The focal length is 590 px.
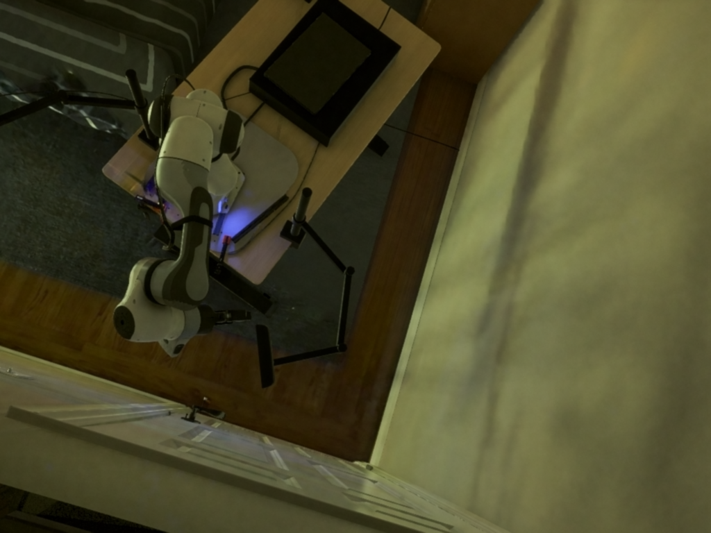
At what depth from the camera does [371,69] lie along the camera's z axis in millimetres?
2178

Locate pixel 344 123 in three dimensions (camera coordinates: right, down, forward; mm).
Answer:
(-42, -525, 2154)

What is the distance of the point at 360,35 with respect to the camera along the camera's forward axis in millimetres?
2200

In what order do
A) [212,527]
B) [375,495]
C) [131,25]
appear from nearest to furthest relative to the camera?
[212,527], [375,495], [131,25]

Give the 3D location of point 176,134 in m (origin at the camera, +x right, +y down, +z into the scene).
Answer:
(-0.382, -0.283, 1.258)

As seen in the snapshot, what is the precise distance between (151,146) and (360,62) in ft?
2.638

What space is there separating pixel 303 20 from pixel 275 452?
152.0 centimetres

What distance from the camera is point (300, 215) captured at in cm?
181.9

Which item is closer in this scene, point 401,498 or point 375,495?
point 375,495

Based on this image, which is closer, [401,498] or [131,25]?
[401,498]

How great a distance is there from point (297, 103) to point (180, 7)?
111.7 cm

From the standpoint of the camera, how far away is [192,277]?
3.897 feet

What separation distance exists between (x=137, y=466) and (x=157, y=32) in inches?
98.47

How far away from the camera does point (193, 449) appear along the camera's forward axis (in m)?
1.075

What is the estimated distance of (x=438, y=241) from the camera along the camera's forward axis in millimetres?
3062

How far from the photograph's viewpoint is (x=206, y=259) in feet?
4.046

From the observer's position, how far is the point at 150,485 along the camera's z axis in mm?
613

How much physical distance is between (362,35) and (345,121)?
341 millimetres

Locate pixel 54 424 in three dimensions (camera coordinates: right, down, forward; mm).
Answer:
(-394, 207, 770)

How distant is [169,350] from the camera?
4.390 ft

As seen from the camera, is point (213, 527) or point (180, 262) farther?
point (180, 262)

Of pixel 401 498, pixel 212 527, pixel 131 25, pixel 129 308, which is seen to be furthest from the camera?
pixel 131 25

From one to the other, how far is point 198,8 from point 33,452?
2.665 metres
